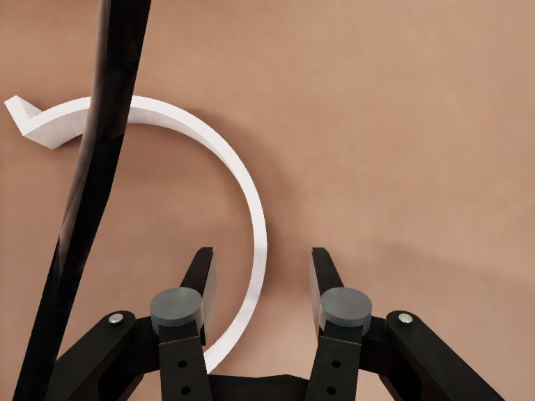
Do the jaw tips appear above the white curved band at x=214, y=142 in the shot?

No

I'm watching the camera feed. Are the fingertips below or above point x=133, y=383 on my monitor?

Above

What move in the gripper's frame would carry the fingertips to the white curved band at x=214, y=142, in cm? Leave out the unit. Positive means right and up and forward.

-2.5, 4.7, 4.4

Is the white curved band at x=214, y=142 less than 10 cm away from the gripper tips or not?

Yes

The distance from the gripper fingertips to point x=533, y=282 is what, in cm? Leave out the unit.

16.0

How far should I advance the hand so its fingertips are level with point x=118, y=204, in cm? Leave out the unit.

5.4

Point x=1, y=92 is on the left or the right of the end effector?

left

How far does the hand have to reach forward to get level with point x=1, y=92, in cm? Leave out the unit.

8.9

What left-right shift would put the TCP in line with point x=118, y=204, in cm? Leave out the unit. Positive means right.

-8.5

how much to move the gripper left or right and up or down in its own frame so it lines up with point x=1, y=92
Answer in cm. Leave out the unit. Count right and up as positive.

-16.0, 6.7

